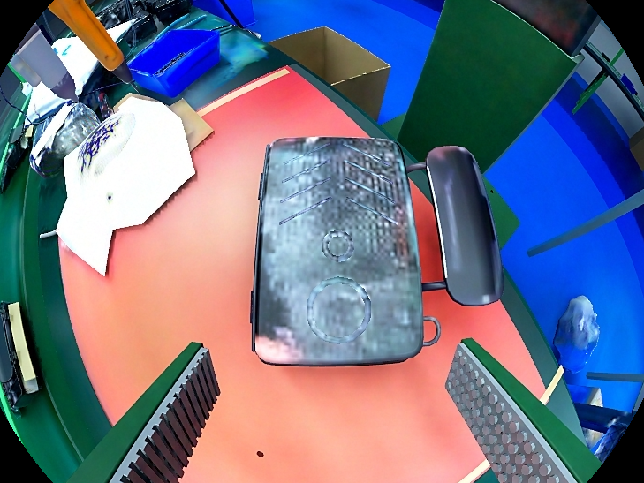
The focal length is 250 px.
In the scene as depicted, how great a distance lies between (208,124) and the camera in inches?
7.69

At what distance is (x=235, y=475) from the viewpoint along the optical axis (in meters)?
0.113

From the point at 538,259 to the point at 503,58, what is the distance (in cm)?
123.2

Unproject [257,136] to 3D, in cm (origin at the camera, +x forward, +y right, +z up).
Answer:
(19.3, -5.5, 8.9)

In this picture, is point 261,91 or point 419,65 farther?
point 419,65

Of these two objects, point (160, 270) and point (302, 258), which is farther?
point (160, 270)

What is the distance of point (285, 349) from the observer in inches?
3.90

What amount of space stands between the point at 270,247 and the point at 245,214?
0.071 meters

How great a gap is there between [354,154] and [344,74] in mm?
1081

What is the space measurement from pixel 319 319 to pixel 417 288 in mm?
47

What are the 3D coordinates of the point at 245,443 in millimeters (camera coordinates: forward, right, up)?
(123, -52, -137)

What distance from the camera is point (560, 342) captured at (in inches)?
28.95

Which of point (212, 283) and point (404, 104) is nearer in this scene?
point (212, 283)

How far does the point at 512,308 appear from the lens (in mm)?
151

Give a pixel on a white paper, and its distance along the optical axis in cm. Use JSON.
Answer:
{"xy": [143, 170], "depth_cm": 16.5}

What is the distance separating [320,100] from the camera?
0.677 feet

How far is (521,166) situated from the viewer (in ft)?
3.547

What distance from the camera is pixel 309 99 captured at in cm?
20.7

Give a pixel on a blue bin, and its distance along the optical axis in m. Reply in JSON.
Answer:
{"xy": [208, 42], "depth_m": 0.194}

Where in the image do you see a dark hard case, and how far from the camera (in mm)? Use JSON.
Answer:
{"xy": [344, 274], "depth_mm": 109}
